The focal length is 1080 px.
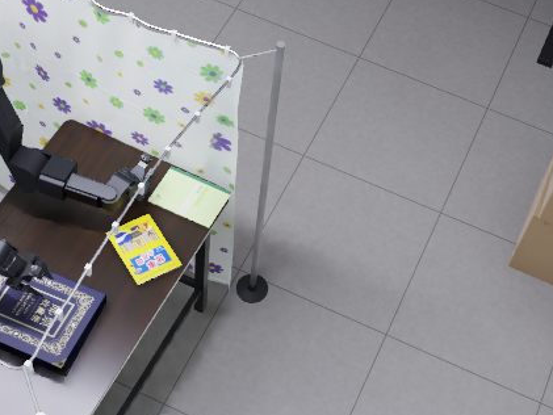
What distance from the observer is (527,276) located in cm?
417.8

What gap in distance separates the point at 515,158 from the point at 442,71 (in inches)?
20.75

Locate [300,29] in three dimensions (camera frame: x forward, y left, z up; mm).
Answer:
(4787, -105, 791)

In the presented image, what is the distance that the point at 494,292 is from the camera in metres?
4.129

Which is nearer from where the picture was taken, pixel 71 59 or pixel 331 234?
pixel 71 59

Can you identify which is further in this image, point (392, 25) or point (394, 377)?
point (392, 25)

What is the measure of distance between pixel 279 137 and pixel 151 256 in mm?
1348

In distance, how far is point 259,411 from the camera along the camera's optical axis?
379.7cm

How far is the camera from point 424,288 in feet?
13.502

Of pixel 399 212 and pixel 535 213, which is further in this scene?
pixel 399 212

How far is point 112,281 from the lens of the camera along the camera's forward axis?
10.482ft

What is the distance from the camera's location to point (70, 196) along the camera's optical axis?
10.429 feet

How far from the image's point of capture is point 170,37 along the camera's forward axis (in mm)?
2948

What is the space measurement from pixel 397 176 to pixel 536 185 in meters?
0.576

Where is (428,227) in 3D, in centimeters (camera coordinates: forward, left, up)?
(426.6, -60.1, -8.0)

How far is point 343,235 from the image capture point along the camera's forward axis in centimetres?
421.6

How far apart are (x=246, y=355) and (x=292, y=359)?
16.6 cm
